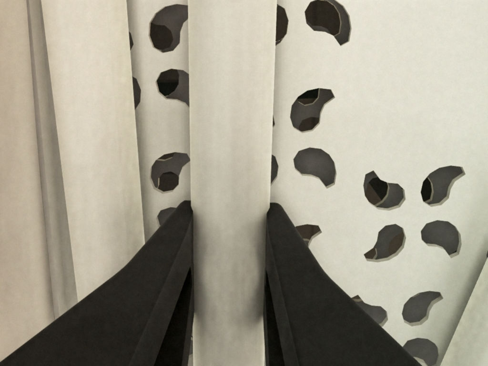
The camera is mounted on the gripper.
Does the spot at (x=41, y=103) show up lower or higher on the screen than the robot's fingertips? Higher
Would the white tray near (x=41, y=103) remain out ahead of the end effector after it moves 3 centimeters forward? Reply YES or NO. NO
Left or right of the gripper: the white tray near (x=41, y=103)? Left
